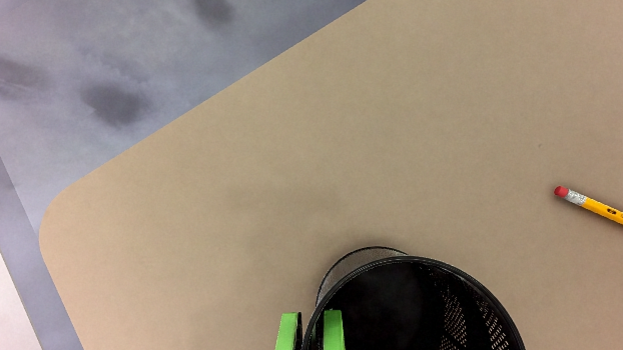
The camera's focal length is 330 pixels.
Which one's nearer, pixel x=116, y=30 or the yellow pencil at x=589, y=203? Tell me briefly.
The yellow pencil at x=589, y=203 sits closer.

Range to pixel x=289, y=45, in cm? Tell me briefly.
Somewhere near 124.4 centimeters.

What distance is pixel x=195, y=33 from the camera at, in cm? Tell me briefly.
128.1 centimeters, roughly.

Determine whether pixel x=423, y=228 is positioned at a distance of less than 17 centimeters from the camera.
No.

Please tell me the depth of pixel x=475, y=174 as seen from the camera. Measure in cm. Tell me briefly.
Looks like 23.4 centimeters.

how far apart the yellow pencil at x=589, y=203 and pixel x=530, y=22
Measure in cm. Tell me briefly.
Around 14.2 centimeters.

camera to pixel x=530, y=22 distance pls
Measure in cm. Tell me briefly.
About 25.1 centimeters.

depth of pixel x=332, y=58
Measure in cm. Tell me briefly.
25.8 centimeters.

